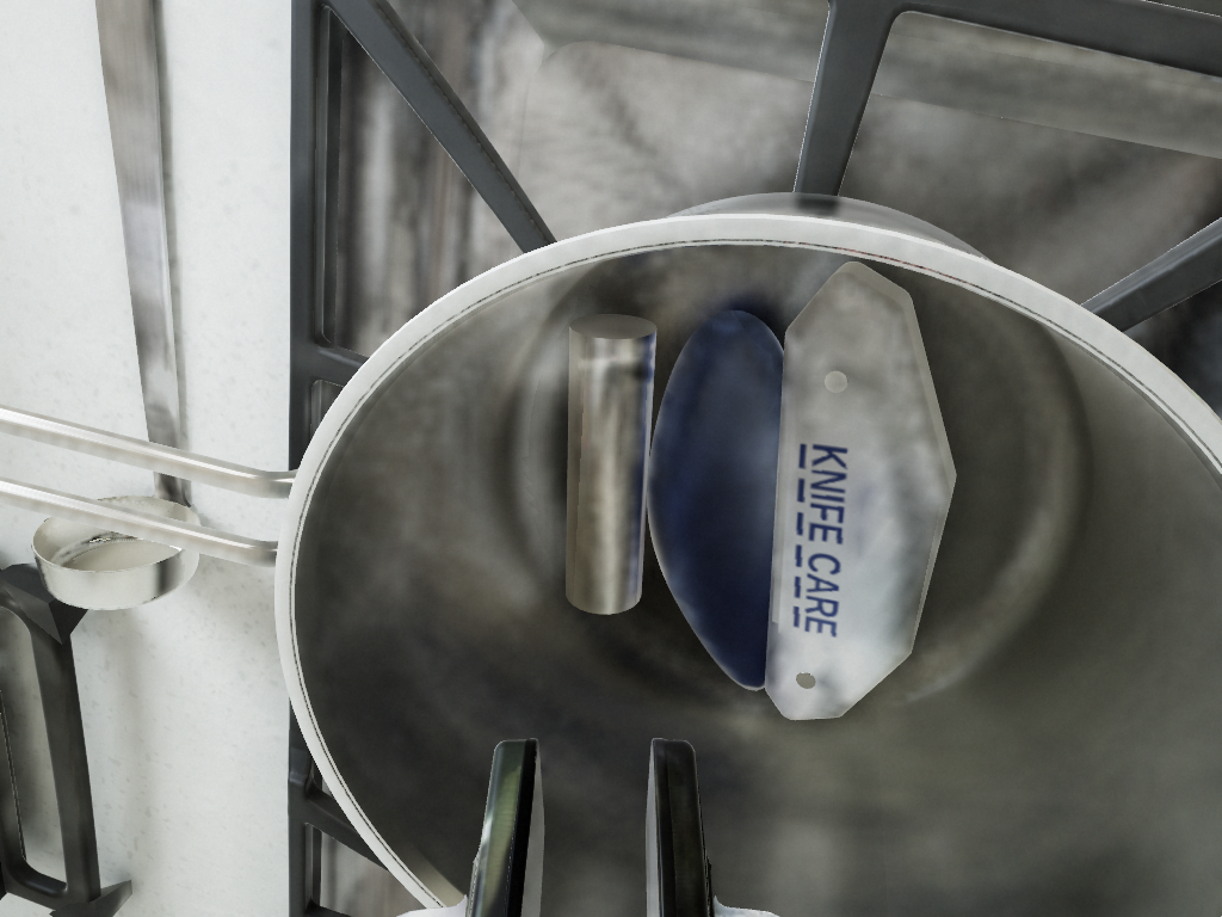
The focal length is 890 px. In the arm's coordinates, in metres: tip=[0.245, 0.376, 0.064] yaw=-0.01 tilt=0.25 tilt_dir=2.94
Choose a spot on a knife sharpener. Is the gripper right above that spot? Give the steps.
Knife sharpener: pixel (767, 562)
Going straight down, the gripper lands at: (699, 490)
Error right in the picture ≈ 0.019 m
Error up in the picture ≈ -0.017 m
Picture right, in the arm's axes = (cos(yaw), sin(yaw)) = (cos(-0.01), sin(-0.01)) = (1.000, -0.010)
Picture up, in the arm's axes = (-sin(yaw), cos(yaw)) = (0.010, 1.000)
Move = error right × picture right + error up × picture up = 0.019 × (1.000, -0.010) + (-0.017) × (0.010, 1.000) = (0.019, -0.017) m
New position = tip + move = (0.245, 0.376) + (0.019, -0.017) = (0.264, 0.359) m
Length of the move = √(0.019² + (-0.017)²) = 0.025 m
Lined up (within 0.02 m)? 0.025 ≥ 0.02, so no
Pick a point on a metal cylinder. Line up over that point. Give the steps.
Metal cylinder: pixel (616, 519)
Going straight down, the gripper lands at: (699, 490)
Error right in the picture ≈ -0.021 m
Error up in the picture ≈ -0.008 m
Picture right, in the arm's axes = (cos(yaw), sin(yaw)) = (cos(-0.01), sin(-0.01)) = (1.000, -0.010)
Picture up, in the arm's axes = (-sin(yaw), cos(yaw)) = (0.010, 1.000)
Move = error right × picture right + error up × picture up = -0.021 × (1.000, -0.010) + (-0.008) × (0.010, 1.000) = (-0.021, -0.008) m
New position = tip + move = (0.245, 0.376) + (-0.021, -0.008) = (0.224, 0.368) m
Length of the move = √((-0.021)² + (-0.008)²) = 0.022 m
Lined up before the move (within 0.02 m)? 0.022 ≥ 0.02, so no
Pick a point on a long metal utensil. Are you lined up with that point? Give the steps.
Long metal utensil: pixel (125, 90)
Going straight down, the gripper lands at: (699, 490)
Error right in the picture ≈ -0.203 m
Error up in the picture ≈ 0.093 m
Picture right, in the arm's axes = (cos(yaw), sin(yaw)) = (cos(-0.01), sin(-0.01)) = (1.000, -0.010)
Picture up, in the arm's axes = (-sin(yaw), cos(yaw)) = (0.010, 1.000)
Move = error right × picture right + error up × picture up = -0.203 × (1.000, -0.010) + 0.093 × (0.010, 1.000) = (-0.202, 0.095) m
New position = tip + move = (0.245, 0.376) + (-0.202, 0.095) = (0.043, 0.471) m
Length of the move = √((-0.202)² + 0.095²) = 0.223 m
Lined up (within 0.02 m)? 0.223 ≥ 0.02, so no
